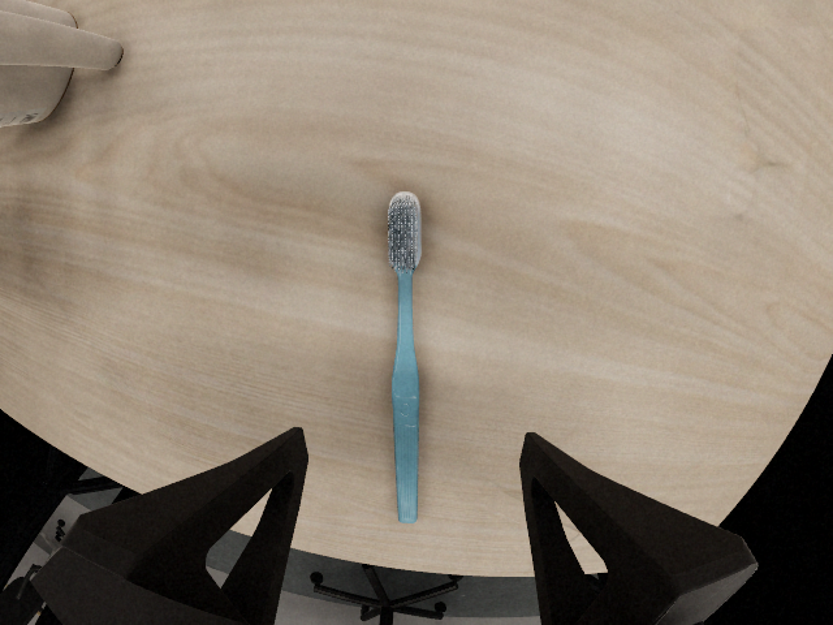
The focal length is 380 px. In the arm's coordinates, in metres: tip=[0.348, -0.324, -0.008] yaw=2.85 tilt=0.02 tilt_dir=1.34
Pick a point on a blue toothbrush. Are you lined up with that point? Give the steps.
Blue toothbrush: at (406, 373)
Where the gripper would land: (417, 359)
Error right in the image ~ -0.005 m
Error up in the image ~ -0.002 m
Image right, in the arm's axes = (cos(yaw), sin(yaw)) = (cos(2.85), sin(2.85)) = (-0.958, 0.287)
Image up, in the arm's axes = (-sin(yaw), cos(yaw)) = (-0.287, -0.958)
Move = error right * image right + error up * image up = -0.005 * (-0.958, 0.287) + (-0.002) * (-0.287, -0.958) = (0.005, 0.000) m
New position = tip + move = (0.348, -0.324) + (0.005, 0.000) = (0.353, -0.324) m
Distance to move = sqrt(0.005**2 + 0.000**2) = 0.005 m
Lined up (within 0.02 m)? 0.005 < 0.02, so yes
